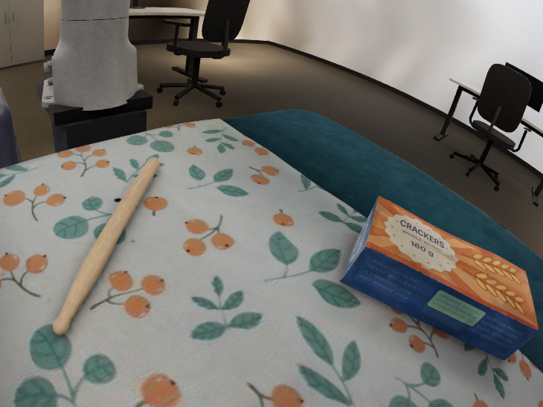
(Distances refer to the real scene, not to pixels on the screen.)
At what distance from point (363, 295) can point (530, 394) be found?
21.1 centimetres

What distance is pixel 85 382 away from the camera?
159 millimetres

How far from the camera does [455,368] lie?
231 millimetres

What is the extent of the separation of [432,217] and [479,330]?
214 millimetres

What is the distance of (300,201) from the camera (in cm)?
38.0

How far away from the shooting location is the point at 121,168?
0.353 m

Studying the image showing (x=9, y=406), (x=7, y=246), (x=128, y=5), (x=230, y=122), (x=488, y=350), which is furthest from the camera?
(x=230, y=122)

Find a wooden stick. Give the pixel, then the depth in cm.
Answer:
(94, 266), 22.0 cm

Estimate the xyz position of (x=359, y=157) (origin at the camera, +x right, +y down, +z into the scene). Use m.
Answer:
(0.147, -0.075, 0.533)

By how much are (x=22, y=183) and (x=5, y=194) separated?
27mm

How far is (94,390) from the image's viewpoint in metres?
0.157

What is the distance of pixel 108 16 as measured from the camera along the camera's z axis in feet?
1.250

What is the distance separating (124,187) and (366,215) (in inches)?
11.06

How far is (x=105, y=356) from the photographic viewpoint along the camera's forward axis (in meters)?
0.178

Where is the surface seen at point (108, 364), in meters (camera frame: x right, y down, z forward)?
(-0.100, 0.103, 0.174)

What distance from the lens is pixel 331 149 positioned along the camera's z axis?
1.745 ft

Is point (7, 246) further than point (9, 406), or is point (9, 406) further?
point (7, 246)

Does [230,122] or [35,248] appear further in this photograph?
[230,122]
